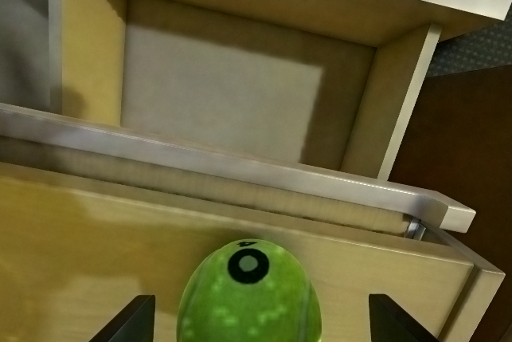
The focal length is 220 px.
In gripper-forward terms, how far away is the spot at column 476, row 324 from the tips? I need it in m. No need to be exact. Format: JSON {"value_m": 0.05}
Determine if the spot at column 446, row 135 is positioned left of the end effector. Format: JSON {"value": false}
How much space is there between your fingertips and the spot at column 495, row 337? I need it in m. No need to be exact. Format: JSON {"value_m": 0.27}
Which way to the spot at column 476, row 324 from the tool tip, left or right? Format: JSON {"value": "right"}
